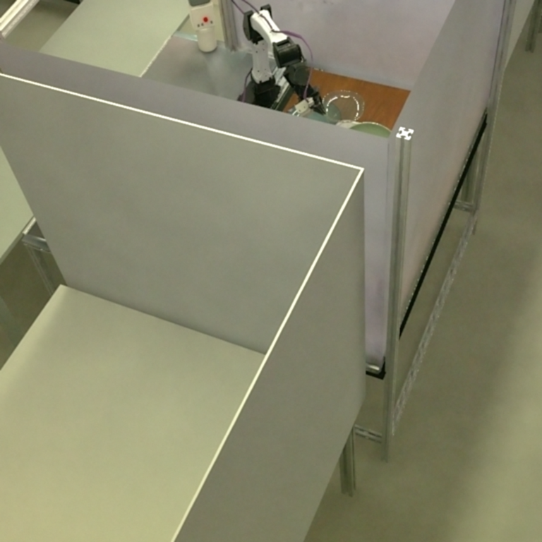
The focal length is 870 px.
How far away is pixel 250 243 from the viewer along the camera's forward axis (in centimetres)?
225.4

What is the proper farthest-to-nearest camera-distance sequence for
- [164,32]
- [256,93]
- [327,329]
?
[164,32] → [256,93] → [327,329]

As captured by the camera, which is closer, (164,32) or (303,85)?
(303,85)

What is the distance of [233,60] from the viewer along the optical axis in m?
3.541

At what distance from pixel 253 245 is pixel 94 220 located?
1.745ft

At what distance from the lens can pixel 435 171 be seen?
103.55 inches

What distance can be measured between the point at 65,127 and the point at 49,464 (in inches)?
39.71

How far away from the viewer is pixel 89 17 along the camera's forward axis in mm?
3856

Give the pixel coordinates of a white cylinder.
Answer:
(205, 8)

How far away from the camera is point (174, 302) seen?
8.850 ft

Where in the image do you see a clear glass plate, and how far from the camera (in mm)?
(351, 101), 3022 mm

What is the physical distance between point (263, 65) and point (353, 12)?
1.319 feet

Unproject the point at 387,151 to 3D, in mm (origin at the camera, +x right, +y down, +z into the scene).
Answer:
(259, -265, 1931)

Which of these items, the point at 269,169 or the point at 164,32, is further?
the point at 164,32

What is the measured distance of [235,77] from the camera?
3477 mm

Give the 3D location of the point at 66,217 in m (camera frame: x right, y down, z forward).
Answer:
(-0.601, -0.157, 2.564)

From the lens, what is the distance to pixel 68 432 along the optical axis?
2.617m

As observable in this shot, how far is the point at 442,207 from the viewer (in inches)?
117.12

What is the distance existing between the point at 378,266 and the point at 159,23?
1.989 metres
